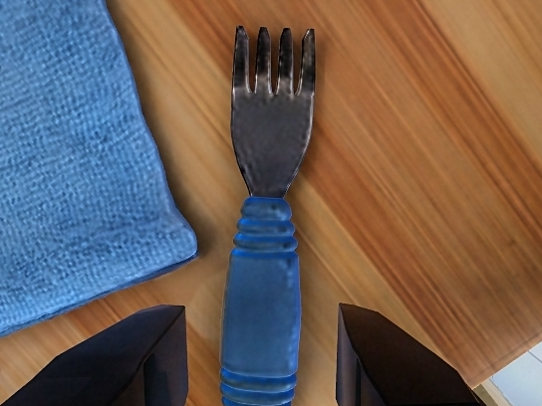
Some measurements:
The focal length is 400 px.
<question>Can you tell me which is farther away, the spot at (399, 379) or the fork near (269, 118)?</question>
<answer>fork near (269, 118)</answer>
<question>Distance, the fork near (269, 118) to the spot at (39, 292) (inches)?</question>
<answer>3.5</answer>
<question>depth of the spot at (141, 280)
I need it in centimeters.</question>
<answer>13.0</answer>
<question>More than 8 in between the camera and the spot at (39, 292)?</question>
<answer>no</answer>
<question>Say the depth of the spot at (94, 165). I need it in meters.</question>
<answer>0.125</answer>
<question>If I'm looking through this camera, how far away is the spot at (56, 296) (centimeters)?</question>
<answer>12.7</answer>
